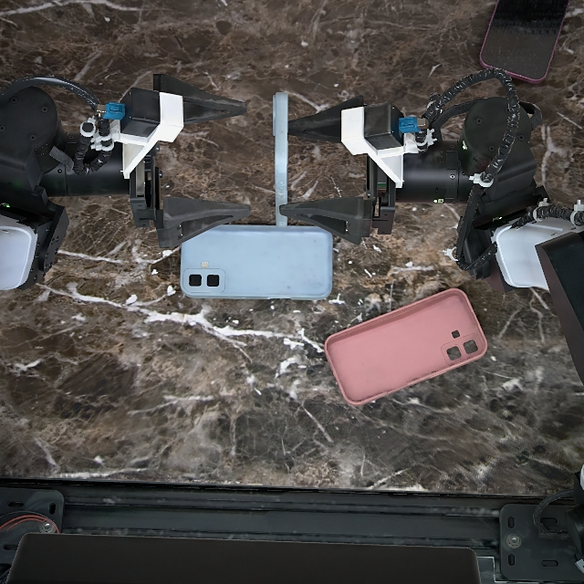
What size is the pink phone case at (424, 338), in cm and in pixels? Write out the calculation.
Physical size ≈ 15.1 cm
Opposite edges: (334, 375), (477, 318)
Size in the image = √((477 − 334)² + (375 − 318)²) = 154 px
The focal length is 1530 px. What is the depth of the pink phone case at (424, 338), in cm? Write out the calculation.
Distance from the camera = focal length × physical size / size in the image = 1530 × 15.1 / 154 = 150.0 cm
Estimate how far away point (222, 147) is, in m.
1.552
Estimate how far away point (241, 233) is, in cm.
151.4
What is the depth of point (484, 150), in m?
1.267
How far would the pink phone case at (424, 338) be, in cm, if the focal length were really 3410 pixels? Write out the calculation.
Distance from the camera = focal length × physical size / size in the image = 3410 × 15.1 / 154 = 334.4 cm
